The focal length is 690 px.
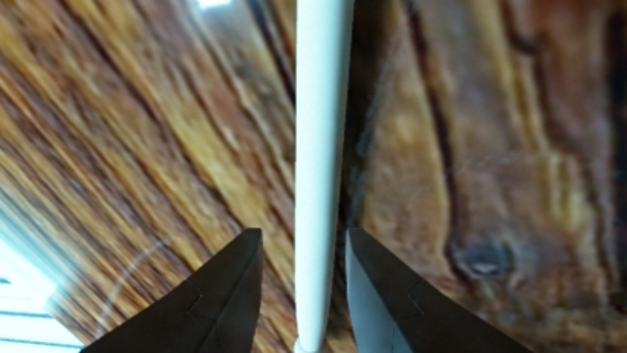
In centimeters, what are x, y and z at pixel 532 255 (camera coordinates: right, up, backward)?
(7.8, -2.8, -24.9)

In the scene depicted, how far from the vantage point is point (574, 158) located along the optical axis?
207 millimetres

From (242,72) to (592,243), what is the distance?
13.0 centimetres

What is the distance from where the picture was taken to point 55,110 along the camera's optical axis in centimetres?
26.1

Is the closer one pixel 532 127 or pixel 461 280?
pixel 532 127

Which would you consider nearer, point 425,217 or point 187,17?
point 187,17

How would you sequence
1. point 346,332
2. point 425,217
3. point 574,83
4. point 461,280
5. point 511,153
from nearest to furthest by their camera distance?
point 574,83
point 511,153
point 425,217
point 461,280
point 346,332

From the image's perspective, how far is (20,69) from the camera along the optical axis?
0.812 ft

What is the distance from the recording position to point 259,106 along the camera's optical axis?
22.8 cm

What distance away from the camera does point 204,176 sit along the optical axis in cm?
26.7

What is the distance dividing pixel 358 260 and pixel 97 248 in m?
0.226

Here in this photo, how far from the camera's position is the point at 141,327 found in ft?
0.375

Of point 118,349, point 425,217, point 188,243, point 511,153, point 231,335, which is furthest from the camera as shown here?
point 188,243

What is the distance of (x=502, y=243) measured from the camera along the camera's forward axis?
9.78 inches

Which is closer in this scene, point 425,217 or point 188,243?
point 425,217

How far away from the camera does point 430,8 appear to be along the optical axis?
0.180m

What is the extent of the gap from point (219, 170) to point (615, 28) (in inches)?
5.78

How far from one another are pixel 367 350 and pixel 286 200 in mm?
125

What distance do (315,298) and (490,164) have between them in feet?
0.325

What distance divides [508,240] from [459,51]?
8.6 centimetres

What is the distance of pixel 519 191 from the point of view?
225 millimetres

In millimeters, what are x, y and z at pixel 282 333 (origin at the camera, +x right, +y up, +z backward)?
(-16, -81, -356)

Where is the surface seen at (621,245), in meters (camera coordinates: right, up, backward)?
(0.102, -0.023, -0.231)
